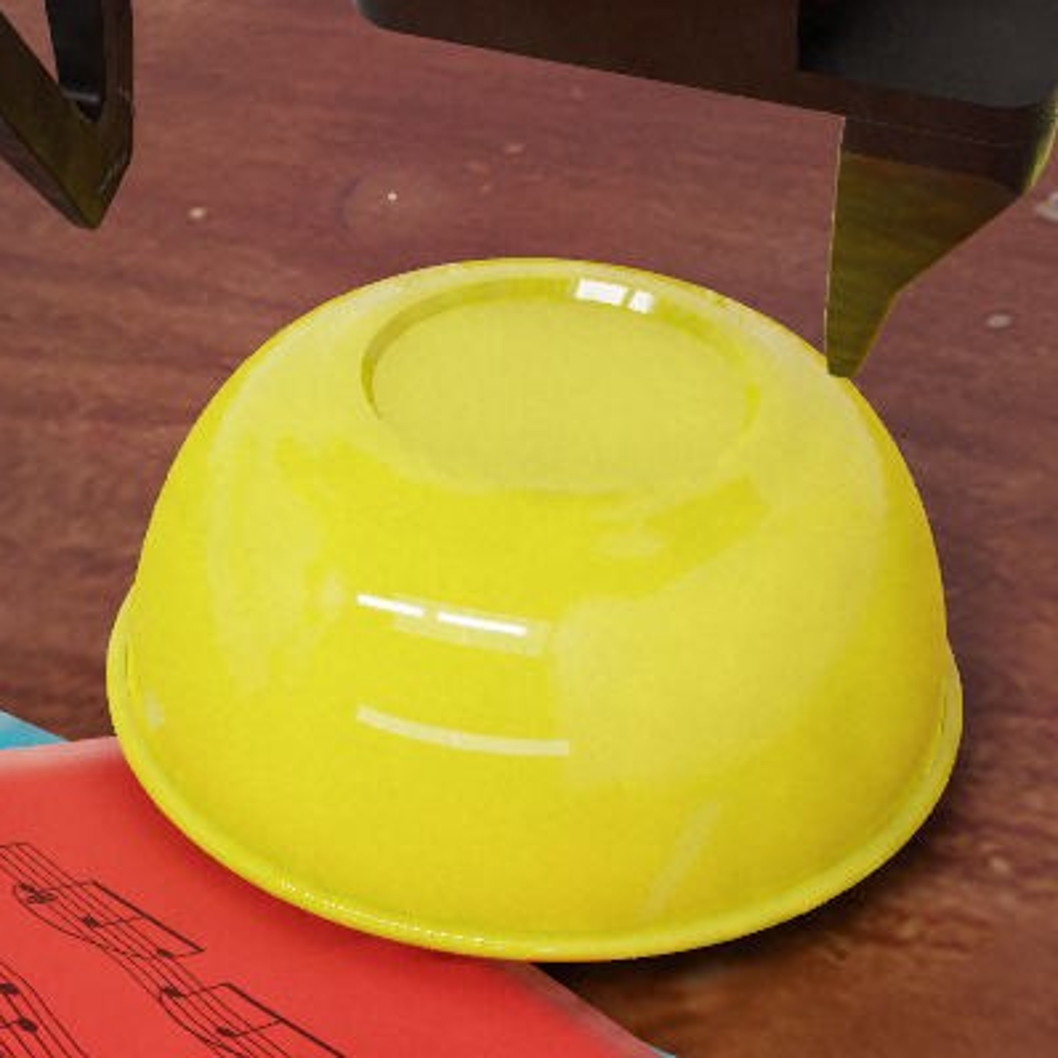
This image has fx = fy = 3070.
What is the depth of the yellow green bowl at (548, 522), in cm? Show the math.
True size ≈ 10.6 cm
Opposite edges: (120, 610), (943, 610)
Size in pixels = 943 − 120 = 823 px
Distance = focal length × true size / size in pixels = 3070 × 10.6 / 823 = 39.5 cm
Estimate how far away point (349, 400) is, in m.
0.384
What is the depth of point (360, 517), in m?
0.369
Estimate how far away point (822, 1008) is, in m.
0.383
